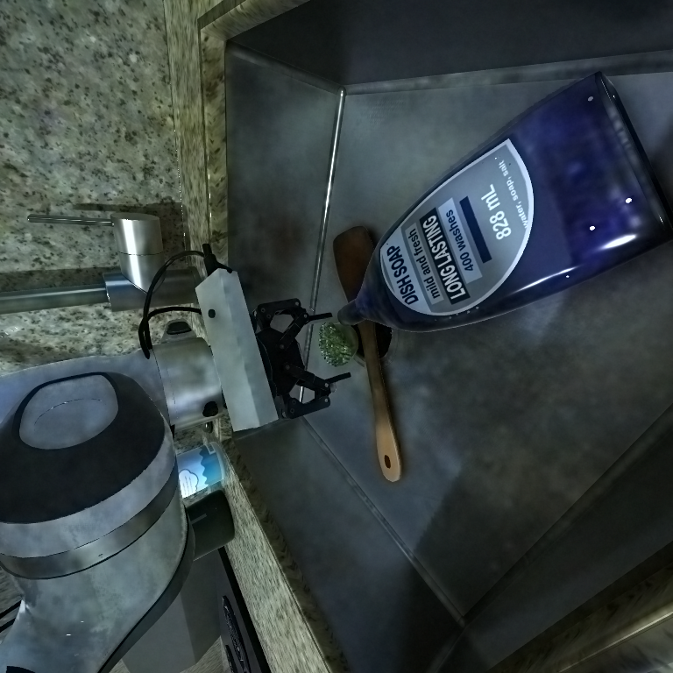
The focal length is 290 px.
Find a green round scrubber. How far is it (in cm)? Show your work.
Pixel: (335, 336)
Opposite edges: (318, 344), (358, 344)
Size in pixels = 358 - 318 = 40 px
True size: about 5.9 cm
Depth = focal length * true size / size in pixels = 290 * 5.9 / 40 = 42.8 cm
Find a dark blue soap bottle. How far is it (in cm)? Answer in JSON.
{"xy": [523, 222], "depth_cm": 17.5}
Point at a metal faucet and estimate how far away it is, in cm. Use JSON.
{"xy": [141, 229], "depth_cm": 33.3}
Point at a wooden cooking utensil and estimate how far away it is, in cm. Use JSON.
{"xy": [381, 411], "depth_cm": 38.6}
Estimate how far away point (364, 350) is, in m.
0.391
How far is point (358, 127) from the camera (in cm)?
33.3
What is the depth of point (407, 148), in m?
0.291
